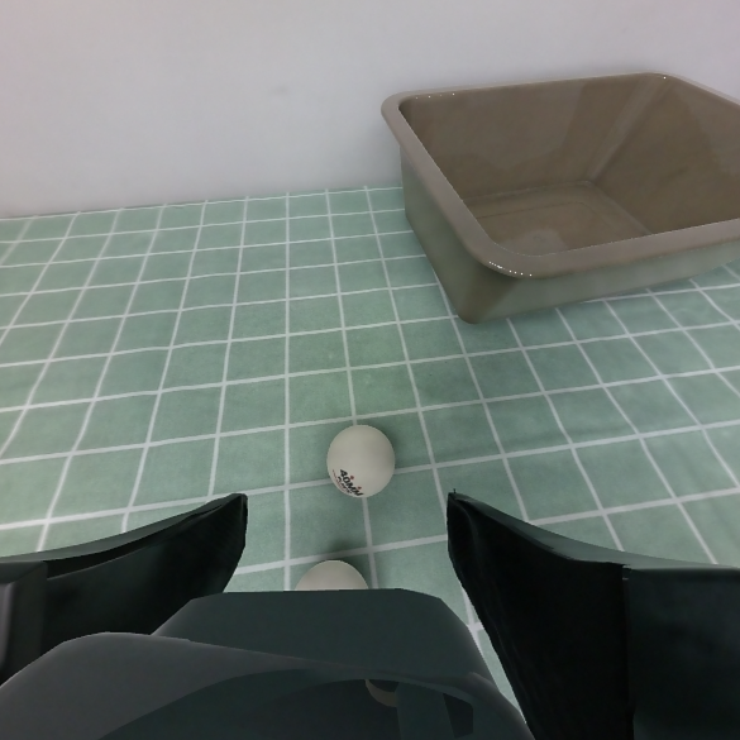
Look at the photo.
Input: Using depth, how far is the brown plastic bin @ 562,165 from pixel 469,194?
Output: 11.2 cm.
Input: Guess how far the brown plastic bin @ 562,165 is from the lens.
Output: 30.0 cm.
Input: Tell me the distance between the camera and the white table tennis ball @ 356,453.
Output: 13.6 cm.
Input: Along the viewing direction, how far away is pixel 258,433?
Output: 17.7 cm.
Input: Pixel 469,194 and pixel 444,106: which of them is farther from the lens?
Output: Pixel 469,194.
